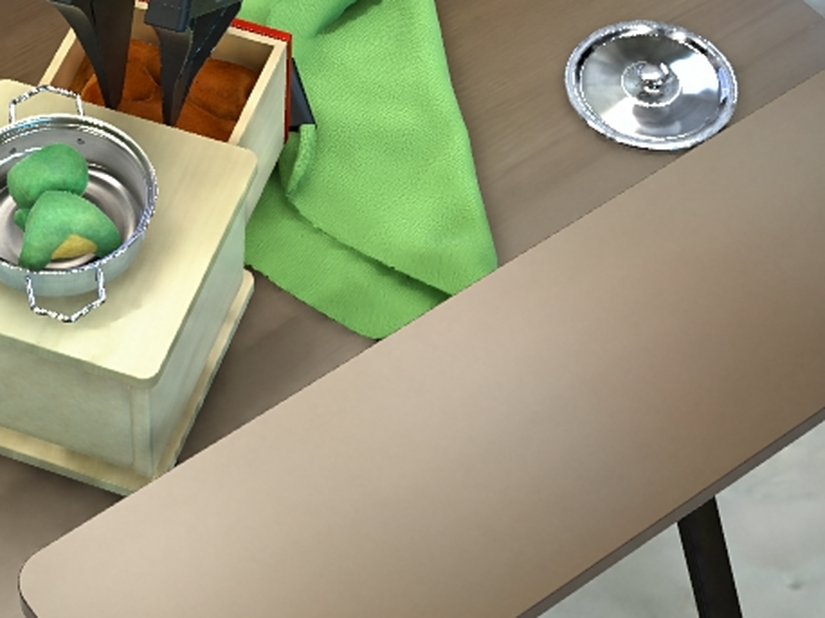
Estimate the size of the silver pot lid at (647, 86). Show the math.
True span ≈ 9.8 cm
Edges: (566, 86), (736, 86)
Apparent span = 736 − 566 = 170 px
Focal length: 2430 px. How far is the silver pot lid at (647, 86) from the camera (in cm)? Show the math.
Distance = focal length × true span ÷ apparent span = 2430 × 9.8 ÷ 170 = 140.1 cm
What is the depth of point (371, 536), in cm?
107.2
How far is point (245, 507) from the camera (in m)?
1.082
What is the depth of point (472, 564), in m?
1.062
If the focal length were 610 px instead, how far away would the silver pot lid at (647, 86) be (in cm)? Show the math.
Distance = focal length × true span ÷ apparent span = 610 × 9.8 ÷ 170 = 35.2 cm
